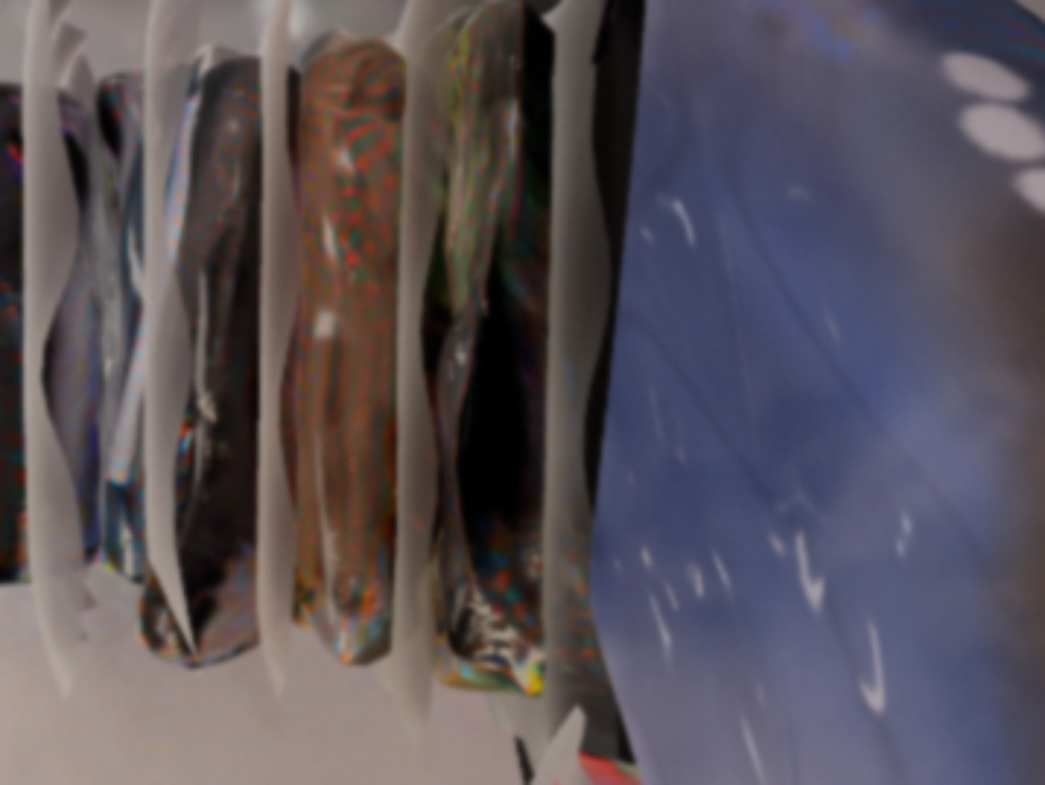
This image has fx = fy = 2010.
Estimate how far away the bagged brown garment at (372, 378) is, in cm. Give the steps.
Actual size ≈ 17.3 cm
Opposite edges: (371, 665), (374, 38)
Apparent size = √((374 − 371)² + (665 − 38)²) = 627 px
Distance = focal length × actual size ÷ apparent size = 2010 × 17.3 ÷ 627 = 55.5 cm
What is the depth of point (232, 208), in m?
0.559
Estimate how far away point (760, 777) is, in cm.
26.9
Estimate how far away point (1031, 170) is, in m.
0.185
